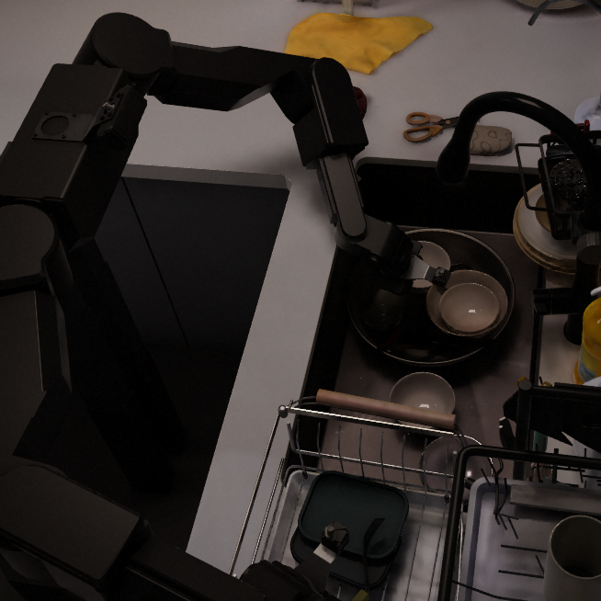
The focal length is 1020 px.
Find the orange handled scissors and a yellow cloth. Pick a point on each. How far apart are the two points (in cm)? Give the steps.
Orange handled scissors: at (434, 119), depth ~ 196.6 cm
Yellow cloth: at (311, 40), depth ~ 215.1 cm
Difference across the image ~ 31.1 cm
Depth difference = 215.1 - 196.6 = 18.5 cm
Straight-line distance = sqrt(difference across the image**2 + depth difference**2) = sqrt(31.1**2 + 18.5**2) = 36.2 cm
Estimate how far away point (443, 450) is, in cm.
169.7
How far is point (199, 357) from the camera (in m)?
2.405
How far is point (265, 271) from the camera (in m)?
2.223
